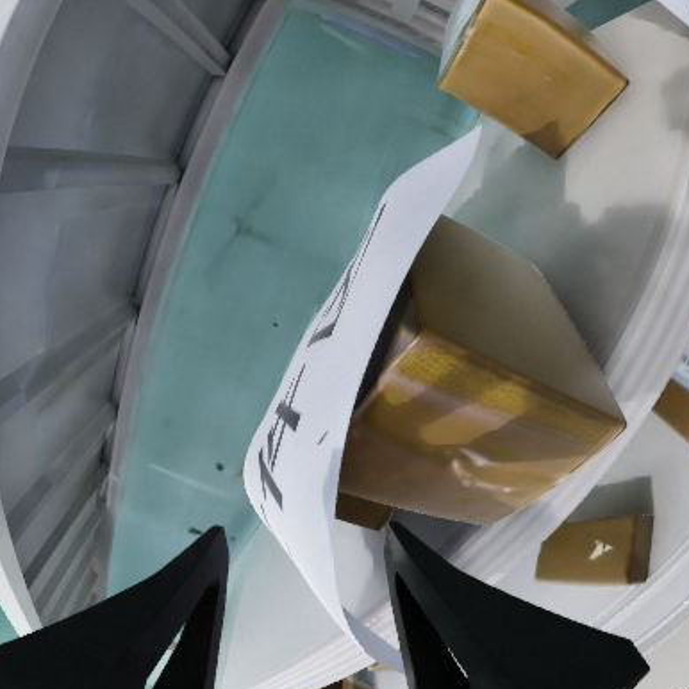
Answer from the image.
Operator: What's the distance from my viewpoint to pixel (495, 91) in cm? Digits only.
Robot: 19.2
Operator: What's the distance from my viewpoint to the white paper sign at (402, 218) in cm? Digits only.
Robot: 14.8
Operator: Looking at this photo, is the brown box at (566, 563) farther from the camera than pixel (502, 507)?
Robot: yes
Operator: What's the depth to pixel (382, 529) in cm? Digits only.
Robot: 26.8
